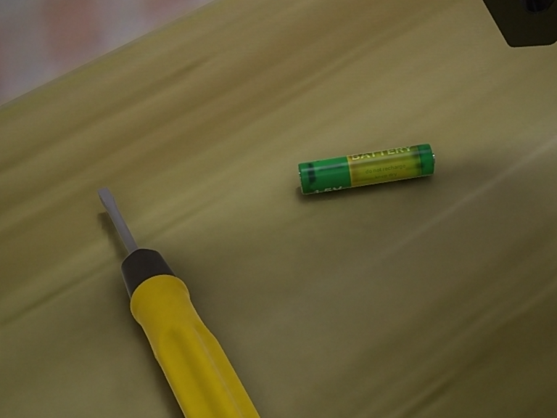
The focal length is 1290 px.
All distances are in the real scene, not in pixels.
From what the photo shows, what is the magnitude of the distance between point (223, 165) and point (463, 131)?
8.3 cm

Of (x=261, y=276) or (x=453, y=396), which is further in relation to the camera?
(x=261, y=276)

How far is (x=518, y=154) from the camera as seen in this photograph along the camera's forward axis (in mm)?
428

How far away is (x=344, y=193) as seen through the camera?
422mm

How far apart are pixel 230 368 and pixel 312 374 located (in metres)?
0.025

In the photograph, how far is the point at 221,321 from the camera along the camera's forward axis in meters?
0.376

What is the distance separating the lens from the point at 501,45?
0.489m

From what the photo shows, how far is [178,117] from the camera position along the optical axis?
0.474 metres

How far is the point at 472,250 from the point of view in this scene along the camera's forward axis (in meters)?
0.389

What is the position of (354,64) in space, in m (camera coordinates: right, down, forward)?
(0.029, -0.055, 0.490)

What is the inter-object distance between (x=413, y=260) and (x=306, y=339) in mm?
45

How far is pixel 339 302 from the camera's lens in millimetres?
377

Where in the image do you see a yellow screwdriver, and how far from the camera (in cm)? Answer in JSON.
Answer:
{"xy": [161, 314], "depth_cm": 35.7}

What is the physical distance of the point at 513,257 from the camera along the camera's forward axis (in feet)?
1.260

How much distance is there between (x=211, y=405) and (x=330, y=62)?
201mm

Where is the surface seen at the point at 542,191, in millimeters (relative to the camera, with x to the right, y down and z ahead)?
(84, -5, 409)

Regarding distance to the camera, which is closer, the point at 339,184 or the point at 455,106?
the point at 339,184
